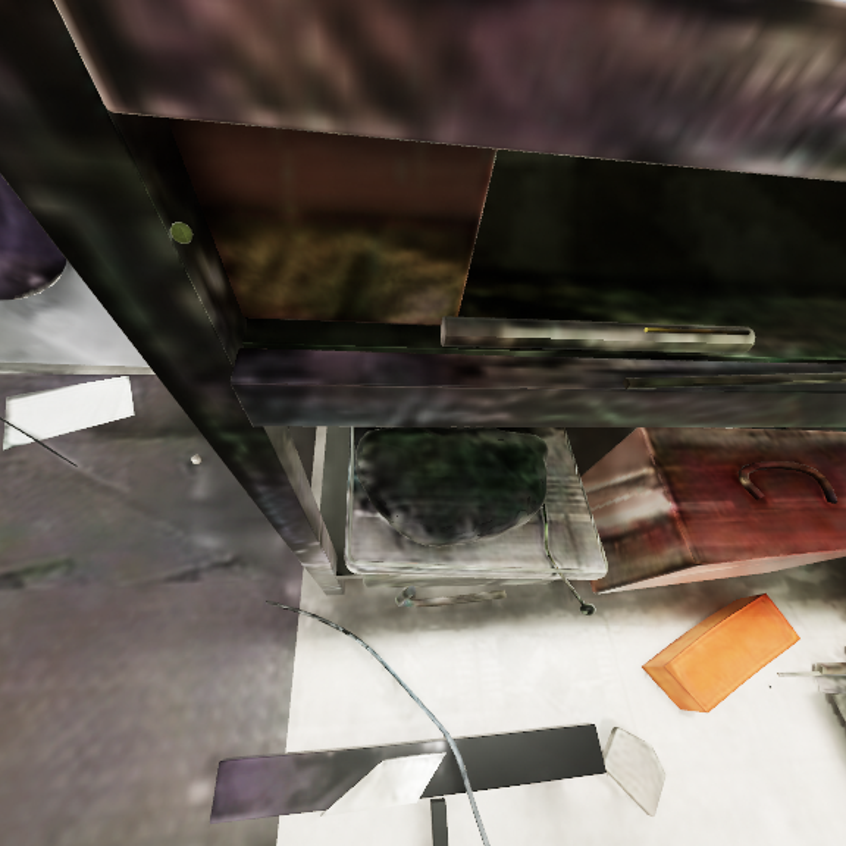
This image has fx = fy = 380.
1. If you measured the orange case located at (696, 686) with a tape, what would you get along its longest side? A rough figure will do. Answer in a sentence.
It's about 31 centimetres long.
